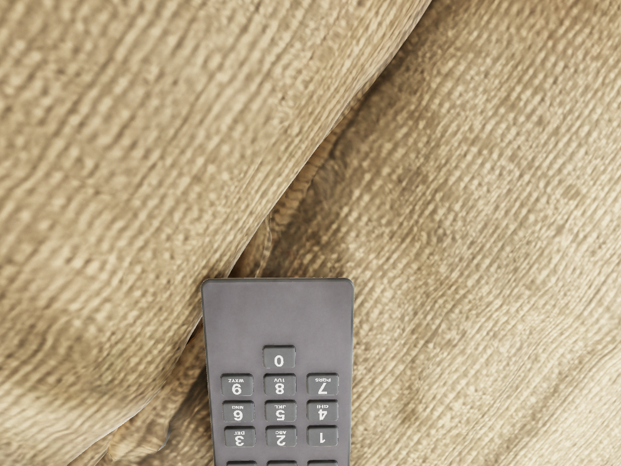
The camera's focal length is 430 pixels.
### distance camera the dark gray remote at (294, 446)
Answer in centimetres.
13.7 cm.

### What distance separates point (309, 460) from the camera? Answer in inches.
5.5 in.

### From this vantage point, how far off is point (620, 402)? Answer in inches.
6.8 in.

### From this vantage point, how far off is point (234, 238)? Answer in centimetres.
13.1 cm.

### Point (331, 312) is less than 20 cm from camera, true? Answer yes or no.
Yes.

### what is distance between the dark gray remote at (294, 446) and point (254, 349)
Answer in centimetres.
3.7 cm.

